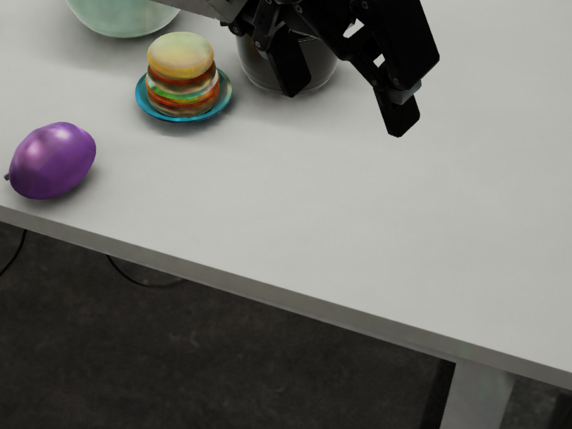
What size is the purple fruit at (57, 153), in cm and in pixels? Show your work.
Physical span ~ 8.0 cm
Opposite edges: (20, 194), (81, 128)
Span in the image = sqrt((81 - 20)**2 + (194 - 128)**2) = 90 px
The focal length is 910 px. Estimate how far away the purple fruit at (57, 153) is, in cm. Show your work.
Distance from the camera = focal length * physical span / span in the image = 910 * 8.0 / 90 = 80.9 cm
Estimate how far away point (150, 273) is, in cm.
177.3
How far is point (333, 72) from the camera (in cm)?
94.3
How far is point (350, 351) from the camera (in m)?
1.639
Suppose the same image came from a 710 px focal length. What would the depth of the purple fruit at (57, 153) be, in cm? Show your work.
Distance from the camera = focal length * physical span / span in the image = 710 * 8.0 / 90 = 63.1 cm
